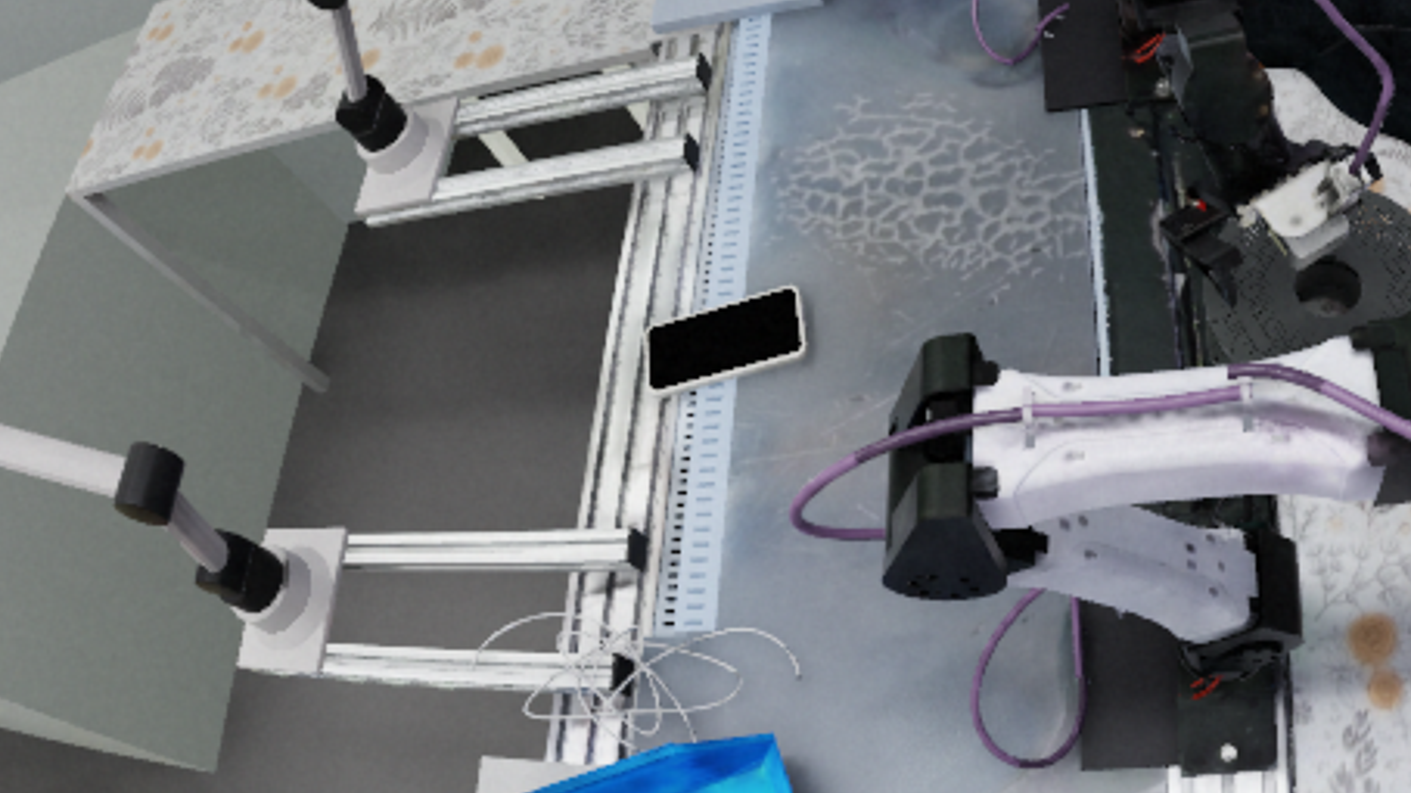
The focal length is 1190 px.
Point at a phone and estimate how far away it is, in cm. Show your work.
Position in the image: (738, 340)
Edge pixels: (647, 363), (804, 320)
Size in the image = √((804 − 647)² + (363 − 320)²) = 163 px
True size ≈ 15.6 cm
Distance = focal length × true size / size in the image = 1190 × 15.6 / 163 = 113.9 cm
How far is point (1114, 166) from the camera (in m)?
1.07
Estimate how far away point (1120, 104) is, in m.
1.10
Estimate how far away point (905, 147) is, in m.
1.15
